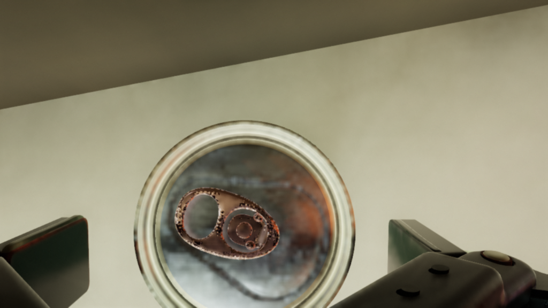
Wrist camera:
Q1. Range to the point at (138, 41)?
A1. 16.1 cm

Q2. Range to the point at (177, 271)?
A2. 10.8 cm

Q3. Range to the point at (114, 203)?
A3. 21.0 cm

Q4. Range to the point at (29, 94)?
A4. 19.9 cm

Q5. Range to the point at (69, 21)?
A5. 13.4 cm

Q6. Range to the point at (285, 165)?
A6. 10.9 cm

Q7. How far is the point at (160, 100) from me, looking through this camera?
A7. 21.3 cm

